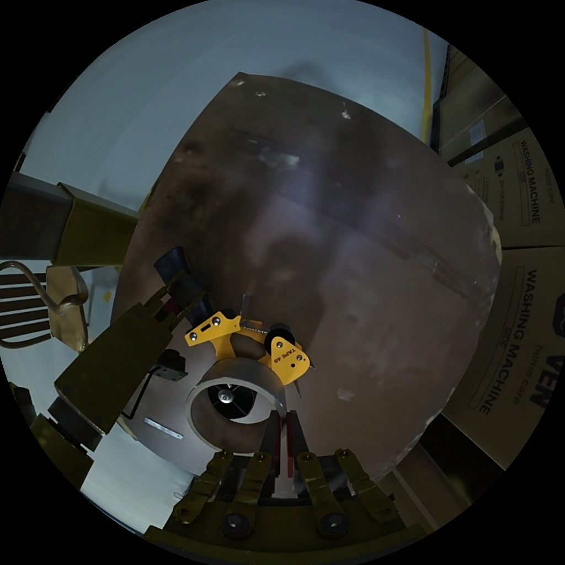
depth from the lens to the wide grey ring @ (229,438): 5.8 in
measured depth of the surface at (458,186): 10.8 in
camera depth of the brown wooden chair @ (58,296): 23.4 in
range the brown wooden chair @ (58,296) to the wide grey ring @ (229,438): 48.8 in
